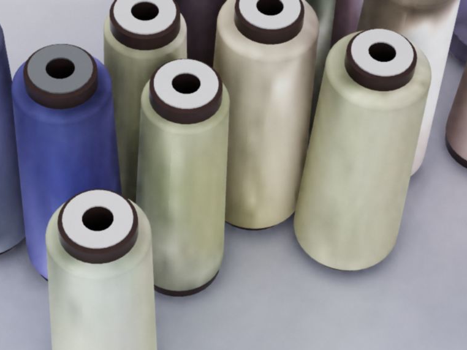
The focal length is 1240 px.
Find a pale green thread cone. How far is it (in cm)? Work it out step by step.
Location: (89, 271)
Opposite edges: (49, 293), (153, 288)
Span in pixels = sqrt((153 - 49)^2 + (293 - 288)^2) = 104 px
Actual span: about 3.7 cm
Distance = focal length * actual span / span in pixels = 1240 * 3.7 / 104 = 44.1 cm
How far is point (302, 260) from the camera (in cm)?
55.5
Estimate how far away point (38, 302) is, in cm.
53.4
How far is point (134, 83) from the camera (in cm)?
47.8
